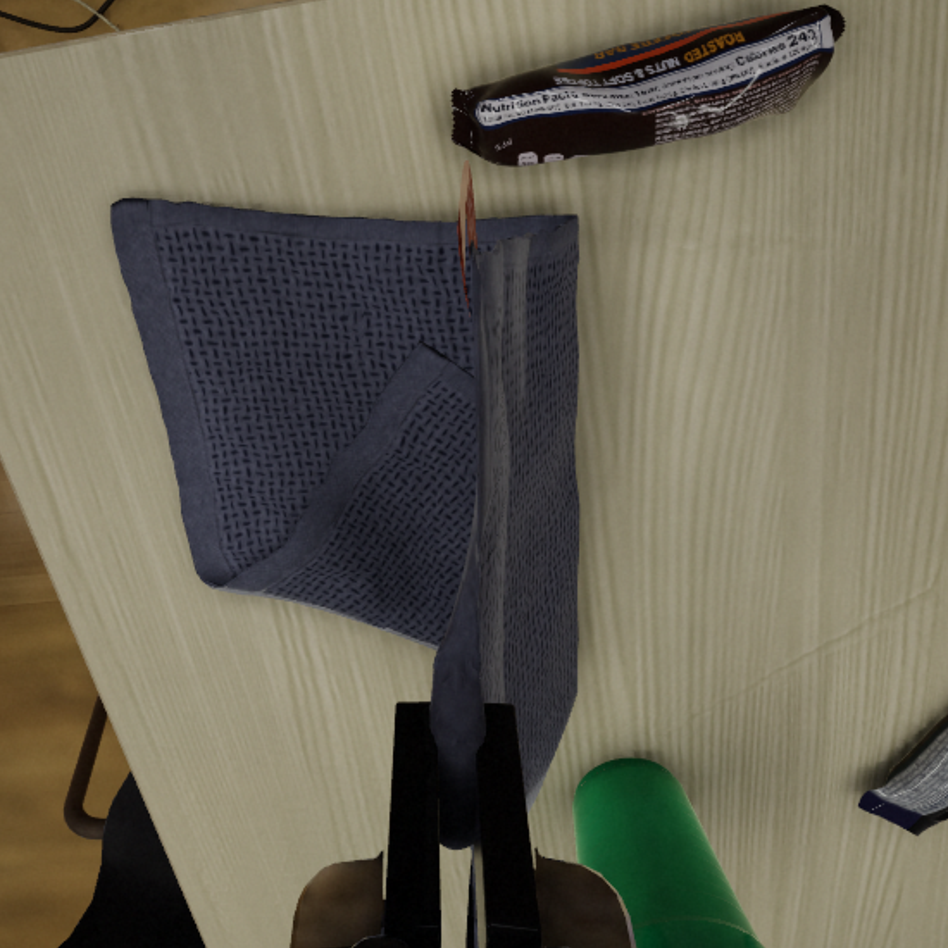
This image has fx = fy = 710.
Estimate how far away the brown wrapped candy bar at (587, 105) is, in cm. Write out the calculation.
Real span: about 12.3 cm
Edge pixels: (451, 135), (833, 53)
Apparent span = sqrt((833 - 451)^2 + (135 - 53)^2) = 391 px
Distance = focal length * real span / apparent span = 710 * 12.3 / 391 = 22.3 cm
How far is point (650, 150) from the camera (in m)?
0.26
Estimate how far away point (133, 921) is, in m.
0.79
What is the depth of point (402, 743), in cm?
11.2
